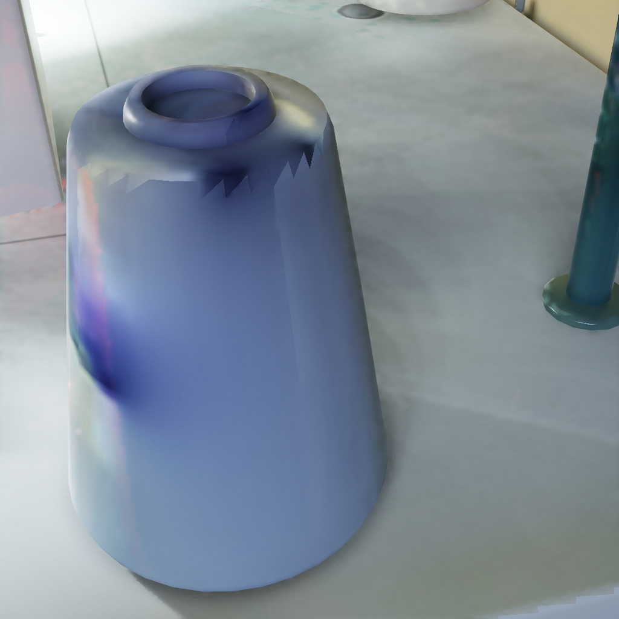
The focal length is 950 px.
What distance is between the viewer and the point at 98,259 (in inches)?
7.04

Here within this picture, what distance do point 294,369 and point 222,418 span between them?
0.017m

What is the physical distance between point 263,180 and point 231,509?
7.1cm

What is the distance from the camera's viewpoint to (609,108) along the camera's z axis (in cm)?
26.0

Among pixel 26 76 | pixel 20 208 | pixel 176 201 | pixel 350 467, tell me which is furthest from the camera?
pixel 20 208

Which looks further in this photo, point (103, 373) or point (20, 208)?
point (20, 208)

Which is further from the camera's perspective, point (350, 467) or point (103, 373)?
point (350, 467)

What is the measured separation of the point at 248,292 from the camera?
17.6 centimetres

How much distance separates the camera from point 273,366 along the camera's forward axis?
0.608ft

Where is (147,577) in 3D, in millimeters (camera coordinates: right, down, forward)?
(-36, 60, 212)

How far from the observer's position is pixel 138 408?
18.9 centimetres

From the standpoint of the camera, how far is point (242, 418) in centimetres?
18.8

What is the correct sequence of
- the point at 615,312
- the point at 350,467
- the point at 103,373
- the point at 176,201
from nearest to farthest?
1. the point at 176,201
2. the point at 103,373
3. the point at 350,467
4. the point at 615,312

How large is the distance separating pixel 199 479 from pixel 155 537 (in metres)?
0.020

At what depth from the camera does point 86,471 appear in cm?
21.0

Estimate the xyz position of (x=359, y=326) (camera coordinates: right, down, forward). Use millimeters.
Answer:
(11, 4, 206)

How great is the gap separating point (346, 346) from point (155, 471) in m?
0.047

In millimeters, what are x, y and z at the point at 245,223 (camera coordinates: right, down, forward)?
(-12, -15, 170)

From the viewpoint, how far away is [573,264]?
292 mm

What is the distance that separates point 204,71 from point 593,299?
154mm

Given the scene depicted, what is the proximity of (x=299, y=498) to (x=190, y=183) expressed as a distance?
7.5 centimetres

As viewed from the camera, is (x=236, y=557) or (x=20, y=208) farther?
(x=20, y=208)

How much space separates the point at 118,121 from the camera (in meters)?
0.183
